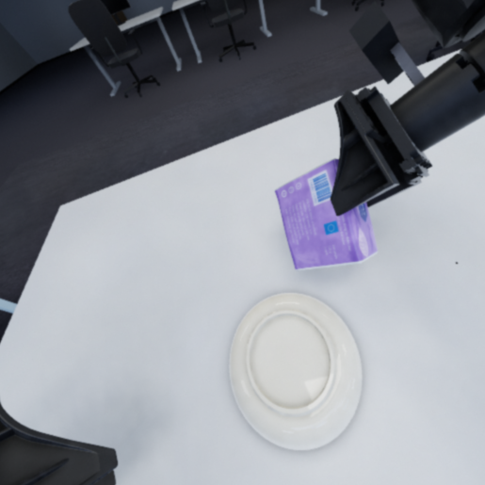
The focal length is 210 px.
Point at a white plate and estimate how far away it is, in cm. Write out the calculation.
Location: (318, 392)
Edge pixels: (229, 371), (361, 371)
Size in the image = 361 − 229 = 132 px
Real size ≈ 16.7 cm
Distance from the camera = focal length × real size / size in the image = 210 × 16.7 / 132 = 26.6 cm
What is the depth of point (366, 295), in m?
0.319
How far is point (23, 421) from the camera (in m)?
0.332
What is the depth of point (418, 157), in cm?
18.5
